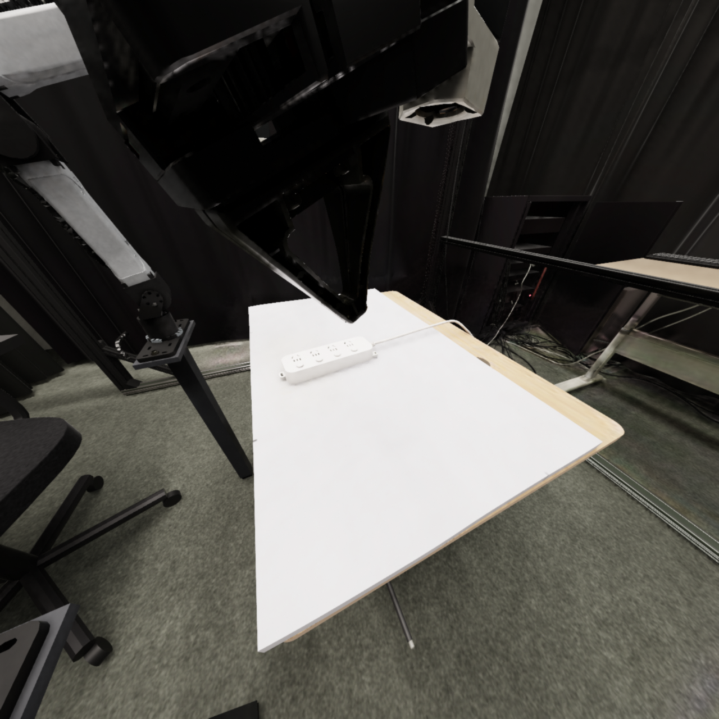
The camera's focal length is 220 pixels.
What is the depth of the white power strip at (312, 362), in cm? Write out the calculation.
Physical span ≈ 21.3 cm
Endpoints: (279, 372), (372, 346)
Span in pixels = √((372 - 279)² + (372 - 346)²) = 97 px
Depth = focal length · physical span / span in pixels = 220 · 21.3 / 97 = 48.3 cm
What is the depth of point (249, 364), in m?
1.537
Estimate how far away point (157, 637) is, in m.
0.603
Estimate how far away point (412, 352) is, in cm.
54.4
